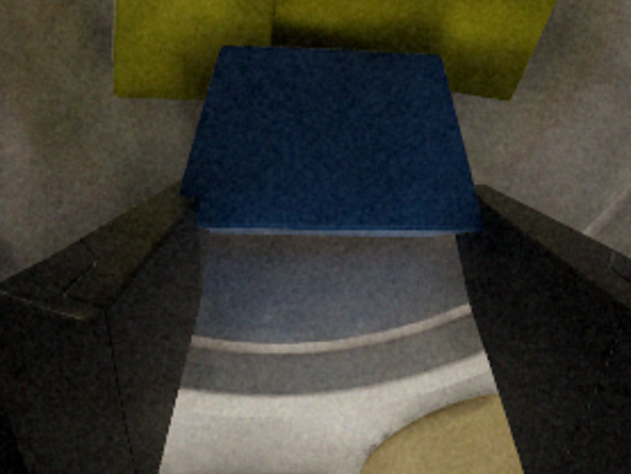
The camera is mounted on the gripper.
the blue block at (265, 162) / the spot at (167, 33) distance (inches): 1.0
measured depth of the spot at (427, 422) (inches): 9.4
further back: the blue block at (265, 162) or the spot at (629, 327): blue block at (265, 162)
